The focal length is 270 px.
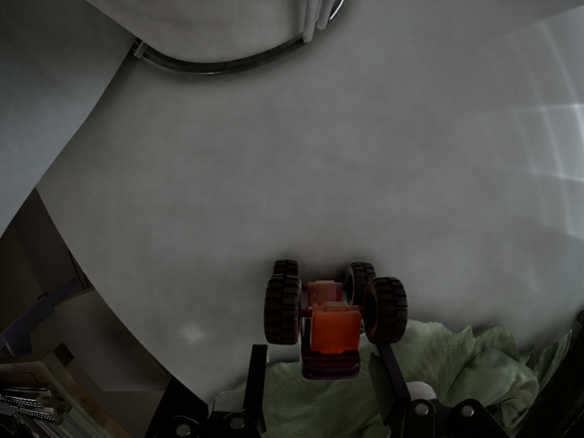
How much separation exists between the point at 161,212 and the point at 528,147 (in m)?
0.247

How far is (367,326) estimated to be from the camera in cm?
10.1

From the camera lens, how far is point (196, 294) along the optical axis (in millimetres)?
155

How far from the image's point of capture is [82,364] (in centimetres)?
80.9

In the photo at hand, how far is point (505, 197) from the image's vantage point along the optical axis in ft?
0.456

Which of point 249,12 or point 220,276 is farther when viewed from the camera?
point 220,276

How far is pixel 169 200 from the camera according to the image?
5.51 inches

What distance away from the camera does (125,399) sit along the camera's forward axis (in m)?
1.212

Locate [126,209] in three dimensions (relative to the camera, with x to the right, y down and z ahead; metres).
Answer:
(-0.101, -0.006, 0.141)

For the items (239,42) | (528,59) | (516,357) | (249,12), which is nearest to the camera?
(249,12)

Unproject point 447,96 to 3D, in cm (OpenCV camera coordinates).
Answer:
(9.0, -7.1, 12.5)

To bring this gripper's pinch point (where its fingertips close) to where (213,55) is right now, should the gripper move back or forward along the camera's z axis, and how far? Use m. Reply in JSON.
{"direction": "back", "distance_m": 0.018}

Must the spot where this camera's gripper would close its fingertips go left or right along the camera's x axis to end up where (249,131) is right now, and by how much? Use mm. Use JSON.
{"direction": "left", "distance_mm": 36}

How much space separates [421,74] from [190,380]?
0.266 metres

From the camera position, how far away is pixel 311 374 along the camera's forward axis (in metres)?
0.090

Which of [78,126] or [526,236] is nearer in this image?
[78,126]

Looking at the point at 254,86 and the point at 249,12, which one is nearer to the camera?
the point at 249,12

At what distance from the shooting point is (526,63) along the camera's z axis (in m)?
0.114

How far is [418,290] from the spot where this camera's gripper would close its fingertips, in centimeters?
7.9

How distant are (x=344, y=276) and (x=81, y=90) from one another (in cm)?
18.0

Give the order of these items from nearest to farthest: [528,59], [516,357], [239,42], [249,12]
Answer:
[249,12] → [239,42] → [528,59] → [516,357]

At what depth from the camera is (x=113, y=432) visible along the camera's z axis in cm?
21.8

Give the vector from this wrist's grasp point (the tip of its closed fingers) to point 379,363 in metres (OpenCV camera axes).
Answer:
(0.025, -0.001, -0.017)

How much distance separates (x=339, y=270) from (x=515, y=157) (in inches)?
5.70

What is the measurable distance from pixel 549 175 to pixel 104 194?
316mm

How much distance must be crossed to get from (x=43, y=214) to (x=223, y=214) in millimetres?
1413

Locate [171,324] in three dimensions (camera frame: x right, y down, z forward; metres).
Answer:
(-0.083, 0.073, 0.161)
